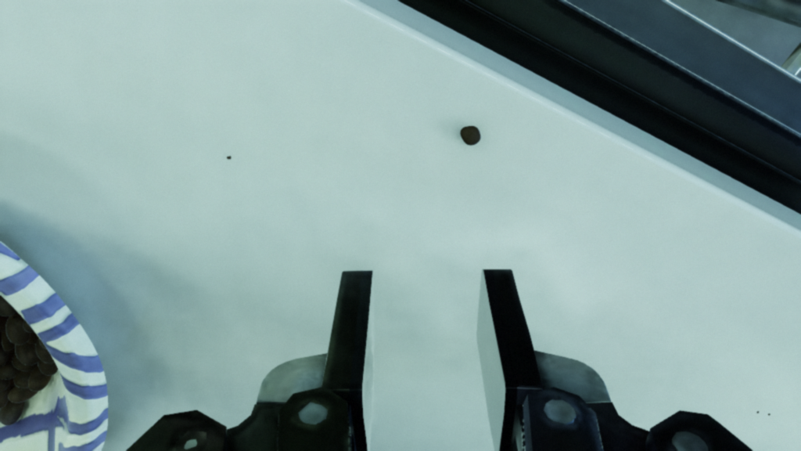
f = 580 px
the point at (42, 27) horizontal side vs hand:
Left
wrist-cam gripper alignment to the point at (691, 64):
107 mm right, 26 mm up
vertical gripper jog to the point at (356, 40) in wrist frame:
48 mm up
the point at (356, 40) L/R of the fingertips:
Left
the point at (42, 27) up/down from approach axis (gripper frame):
52 mm up
